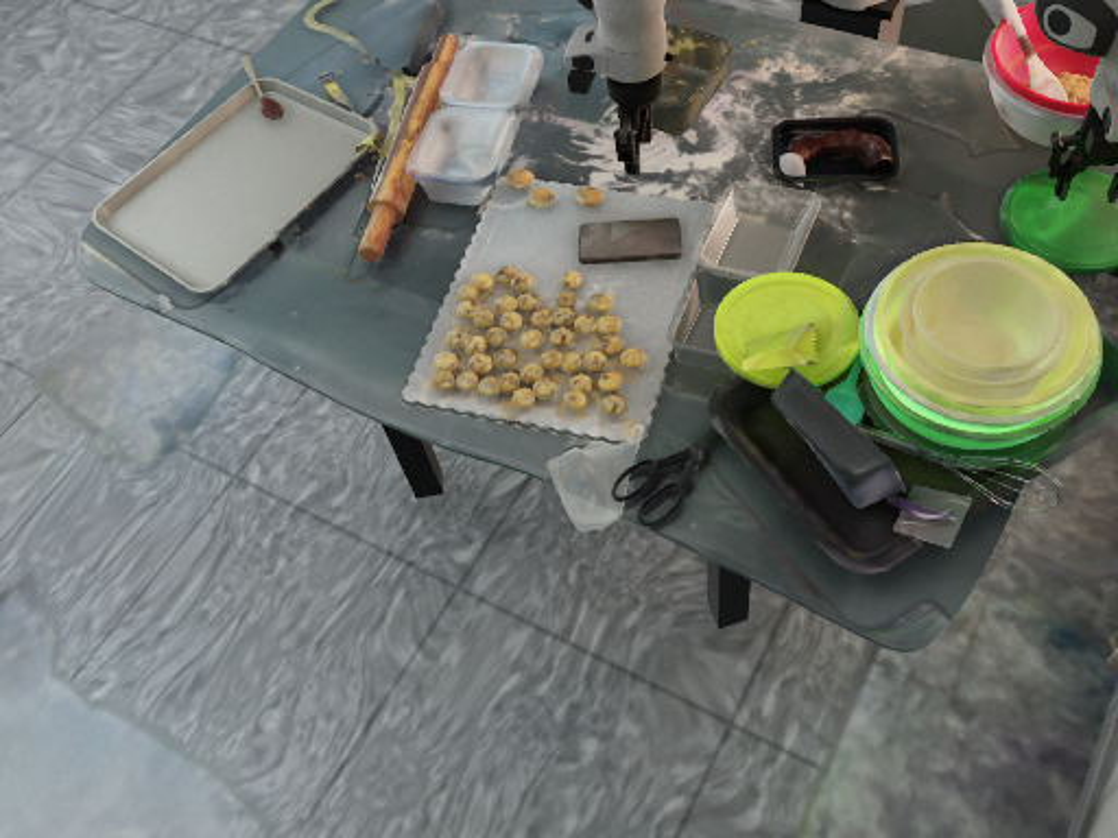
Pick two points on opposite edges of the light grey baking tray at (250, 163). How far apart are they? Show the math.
Actual size ≈ 40.7 cm
Opposite edges: (146, 259), (322, 98)
Size in the image = √((322 - 146)² + (259 - 98)²) = 239 px
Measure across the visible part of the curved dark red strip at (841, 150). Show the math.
Actual size ≈ 15.4 cm
Opposite edges: (779, 157), (886, 146)
Size in the image = √((886 - 779)² + (157 - 146)²) = 108 px
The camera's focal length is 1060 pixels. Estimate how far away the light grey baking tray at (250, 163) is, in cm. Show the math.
Distance from the camera = focal length · actual size / size in the image = 1060 · 40.7 / 239 = 180.5 cm
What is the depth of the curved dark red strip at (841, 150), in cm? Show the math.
Distance from the camera = focal length · actual size / size in the image = 1060 · 15.4 / 108 = 151.1 cm
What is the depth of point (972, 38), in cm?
215.9
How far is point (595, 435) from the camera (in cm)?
137.8
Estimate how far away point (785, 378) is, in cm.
128.7
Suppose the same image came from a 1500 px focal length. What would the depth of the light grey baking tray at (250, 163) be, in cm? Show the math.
Distance from the camera = focal length · actual size / size in the image = 1500 · 40.7 / 239 = 255.4 cm
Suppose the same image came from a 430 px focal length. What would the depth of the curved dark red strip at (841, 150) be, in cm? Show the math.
Distance from the camera = focal length · actual size / size in the image = 430 · 15.4 / 108 = 61.3 cm
